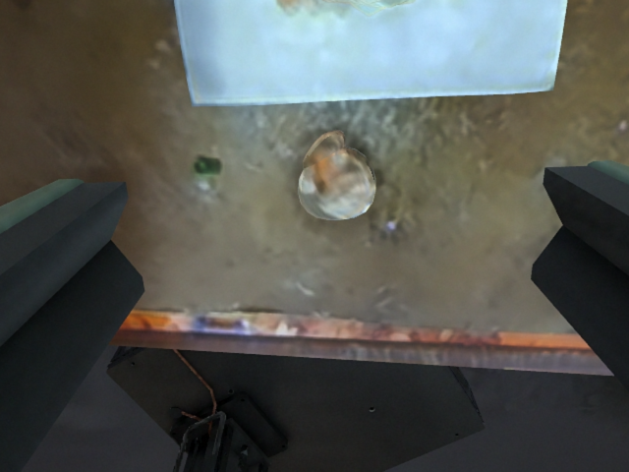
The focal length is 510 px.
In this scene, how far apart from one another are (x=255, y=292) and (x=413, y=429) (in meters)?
1.04

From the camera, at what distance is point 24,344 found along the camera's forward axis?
0.06 meters

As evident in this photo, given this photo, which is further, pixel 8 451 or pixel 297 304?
pixel 297 304

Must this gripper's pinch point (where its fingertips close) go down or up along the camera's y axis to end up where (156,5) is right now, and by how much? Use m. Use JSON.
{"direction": "up", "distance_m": 0.040}

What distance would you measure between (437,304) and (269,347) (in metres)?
0.04

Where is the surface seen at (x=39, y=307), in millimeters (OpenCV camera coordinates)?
(-37, 10, 69)

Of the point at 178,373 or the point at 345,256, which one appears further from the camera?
the point at 178,373

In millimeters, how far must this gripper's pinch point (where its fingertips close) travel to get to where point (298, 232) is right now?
21

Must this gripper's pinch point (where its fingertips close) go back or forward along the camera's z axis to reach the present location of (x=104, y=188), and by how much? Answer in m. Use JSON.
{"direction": "back", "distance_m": 0.018}

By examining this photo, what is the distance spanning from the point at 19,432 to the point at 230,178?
0.228 feet

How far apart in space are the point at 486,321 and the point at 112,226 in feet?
0.31

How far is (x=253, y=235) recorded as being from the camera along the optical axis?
12.2cm

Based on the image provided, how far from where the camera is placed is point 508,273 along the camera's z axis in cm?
12.6

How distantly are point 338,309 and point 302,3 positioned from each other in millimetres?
72

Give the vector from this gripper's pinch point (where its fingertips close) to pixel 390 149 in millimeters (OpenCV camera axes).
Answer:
(13, -14, 10)

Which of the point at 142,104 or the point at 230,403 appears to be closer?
the point at 142,104

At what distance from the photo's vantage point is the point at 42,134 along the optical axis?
0.11 metres

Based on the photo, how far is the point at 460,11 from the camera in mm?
100

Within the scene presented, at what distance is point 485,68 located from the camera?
0.342 ft

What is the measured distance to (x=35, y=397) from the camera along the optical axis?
0.06 m

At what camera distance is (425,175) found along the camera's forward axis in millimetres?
115

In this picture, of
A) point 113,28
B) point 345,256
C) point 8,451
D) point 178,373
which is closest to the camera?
point 8,451

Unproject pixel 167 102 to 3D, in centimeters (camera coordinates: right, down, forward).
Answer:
(-3.1, -2.8, 10.9)

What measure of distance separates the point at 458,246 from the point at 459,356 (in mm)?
33

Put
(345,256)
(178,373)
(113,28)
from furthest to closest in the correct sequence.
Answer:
(178,373) → (345,256) → (113,28)

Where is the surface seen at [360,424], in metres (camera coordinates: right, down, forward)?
(0.095, 0.390, 1.060)

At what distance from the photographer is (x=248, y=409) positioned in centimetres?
102.4
